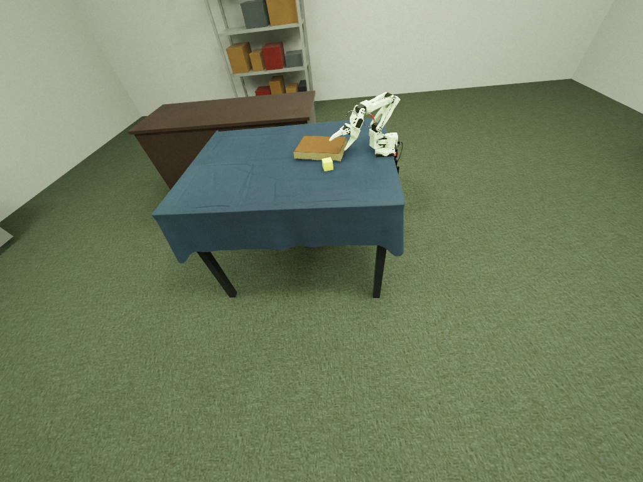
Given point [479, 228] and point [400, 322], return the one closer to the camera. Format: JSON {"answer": "point [400, 322]"}
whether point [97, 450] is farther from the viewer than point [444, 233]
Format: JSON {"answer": false}
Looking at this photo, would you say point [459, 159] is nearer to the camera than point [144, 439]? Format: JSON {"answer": false}
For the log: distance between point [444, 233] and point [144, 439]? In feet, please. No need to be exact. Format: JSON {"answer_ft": 7}
